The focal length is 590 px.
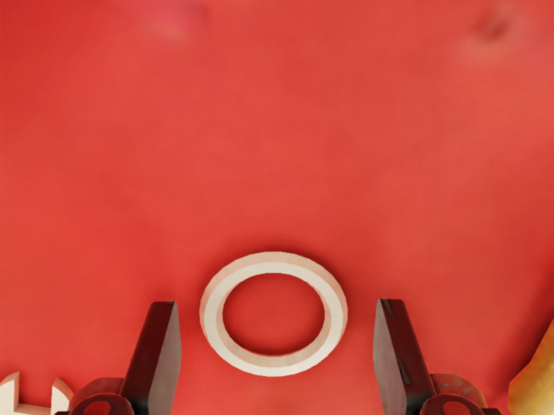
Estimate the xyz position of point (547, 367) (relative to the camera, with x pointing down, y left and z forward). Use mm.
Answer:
(44, -74, 161)

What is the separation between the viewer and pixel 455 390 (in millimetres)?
123

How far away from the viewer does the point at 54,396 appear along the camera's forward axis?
0.175 metres

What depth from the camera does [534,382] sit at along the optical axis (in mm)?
164

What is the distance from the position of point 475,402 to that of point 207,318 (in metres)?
0.073

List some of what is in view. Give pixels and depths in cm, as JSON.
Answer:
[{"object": "off-white ring", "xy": [235, 272], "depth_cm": 15.5}]

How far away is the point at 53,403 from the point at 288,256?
8.6 cm

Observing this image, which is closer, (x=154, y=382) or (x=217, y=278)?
(x=154, y=382)

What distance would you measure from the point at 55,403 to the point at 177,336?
5.2 cm

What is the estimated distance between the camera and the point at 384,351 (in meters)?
0.144

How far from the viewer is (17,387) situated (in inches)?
6.98

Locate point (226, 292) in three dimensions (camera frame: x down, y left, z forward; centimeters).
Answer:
(2.3, 1.4, 15.8)

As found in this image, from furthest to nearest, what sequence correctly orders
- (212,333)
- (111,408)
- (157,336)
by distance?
(212,333) → (157,336) → (111,408)

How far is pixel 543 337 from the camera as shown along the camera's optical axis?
0.166m

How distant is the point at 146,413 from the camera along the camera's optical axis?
0.120 meters

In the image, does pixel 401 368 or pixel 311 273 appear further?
pixel 311 273

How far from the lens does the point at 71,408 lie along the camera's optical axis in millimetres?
122

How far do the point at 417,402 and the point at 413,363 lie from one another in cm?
1.0
